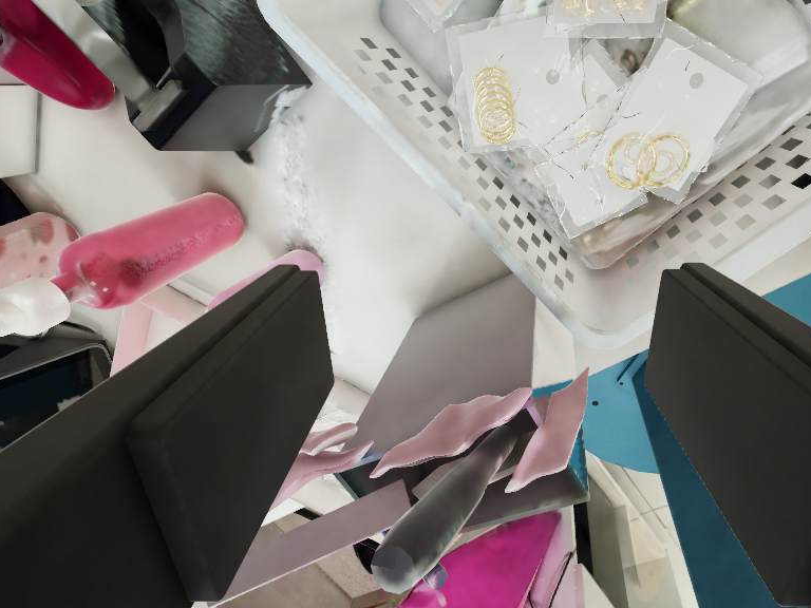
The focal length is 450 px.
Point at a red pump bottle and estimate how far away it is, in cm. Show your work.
Position in the image: (124, 263)
Edge pixels: (134, 218), (159, 288)
Span in the image = √((159 - 134)² + (288 - 218)²) = 74 px
Actual span ≈ 4.1 cm
Depth = focal length · actual span / span in the image = 450 · 4.1 / 74 = 24.9 cm
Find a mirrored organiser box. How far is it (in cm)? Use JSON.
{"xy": [464, 442], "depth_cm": 16.5}
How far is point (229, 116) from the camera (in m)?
0.241
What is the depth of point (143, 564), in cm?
3.9
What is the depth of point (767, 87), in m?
0.221
